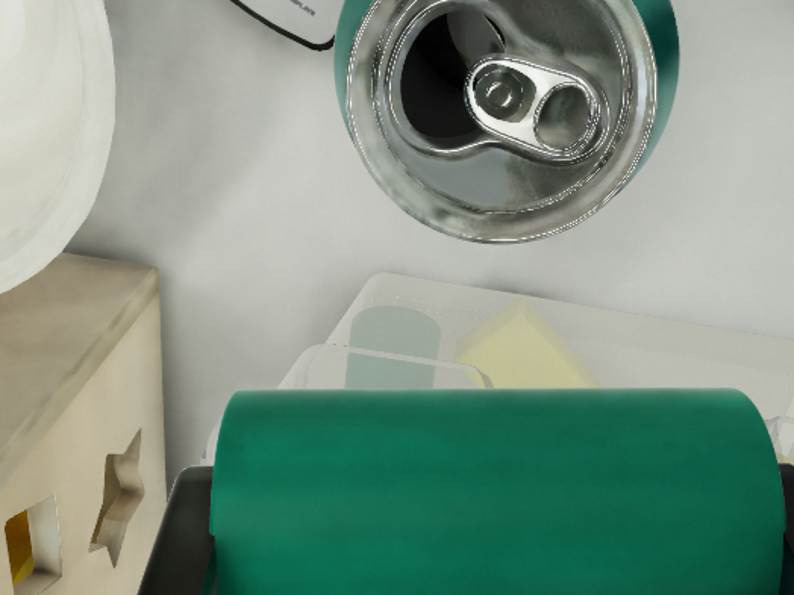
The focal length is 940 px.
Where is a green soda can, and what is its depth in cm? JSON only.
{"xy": [544, 123], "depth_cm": 16.6}
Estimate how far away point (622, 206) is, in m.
0.30
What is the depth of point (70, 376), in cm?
26.7
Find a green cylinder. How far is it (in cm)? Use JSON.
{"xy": [315, 489], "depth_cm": 9.8}
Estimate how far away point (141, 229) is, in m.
0.32
